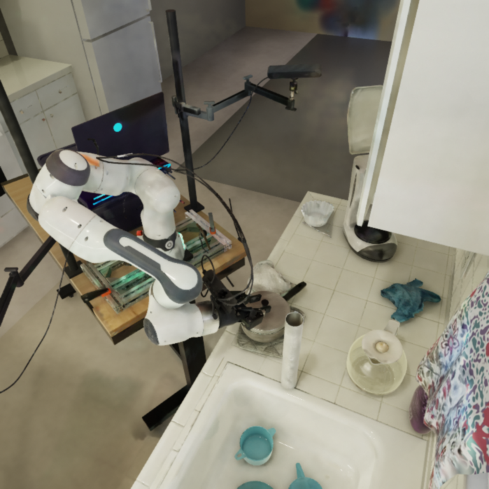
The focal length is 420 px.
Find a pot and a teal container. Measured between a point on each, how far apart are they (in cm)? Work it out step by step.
Pot: pixel (251, 335), depth ~ 124.5 cm
Teal container: pixel (262, 441), depth ~ 123.3 cm
Offset across the image ~ 31.3 cm
Depth offset = 124.5 - 123.3 = 1.2 cm
Straight-line distance = sqrt(offset across the image**2 + depth offset**2) = sqrt(31.3**2 + 1.2**2) = 31.3 cm
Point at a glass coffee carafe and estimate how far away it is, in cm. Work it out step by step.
Position in the image: (384, 365)
Opposite edges: (370, 331), (382, 395)
Span in pixels = sqrt((382 - 370)**2 + (395 - 331)**2) = 65 px
Physical span ~ 16.9 cm
Depth = focal length * physical span / span in pixels = 420 * 16.9 / 65 = 109.2 cm
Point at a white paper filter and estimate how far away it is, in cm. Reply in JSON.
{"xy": [314, 212], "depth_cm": 172.7}
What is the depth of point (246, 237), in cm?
301.3
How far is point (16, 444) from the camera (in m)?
1.960
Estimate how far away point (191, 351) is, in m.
1.810
